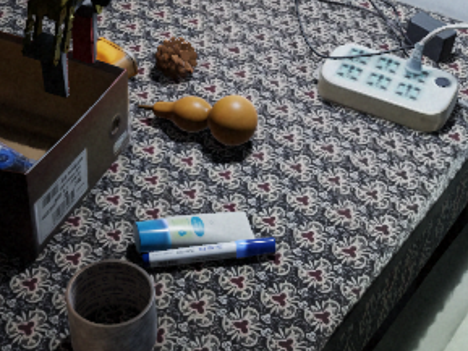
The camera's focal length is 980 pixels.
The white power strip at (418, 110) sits 1157 mm from the camera.
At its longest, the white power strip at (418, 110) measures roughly 170 mm.
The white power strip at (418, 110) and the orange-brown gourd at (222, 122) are 235 mm apart.
